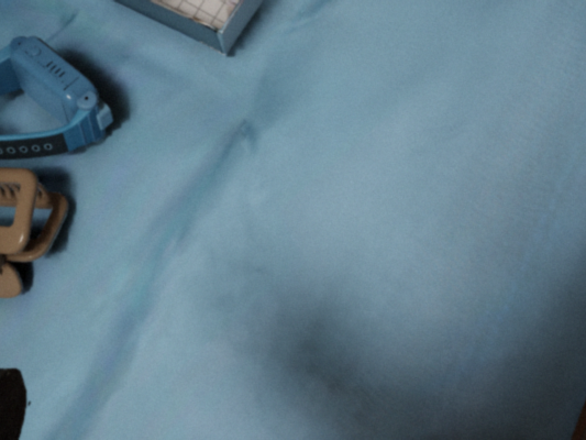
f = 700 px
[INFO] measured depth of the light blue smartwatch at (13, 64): 32.3cm.
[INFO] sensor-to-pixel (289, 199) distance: 31.2cm.
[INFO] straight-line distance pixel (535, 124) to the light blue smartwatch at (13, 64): 23.7cm.
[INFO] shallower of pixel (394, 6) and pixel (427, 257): Pixel (427, 257).
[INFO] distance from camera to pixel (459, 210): 29.6cm.
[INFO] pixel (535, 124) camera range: 30.2cm.
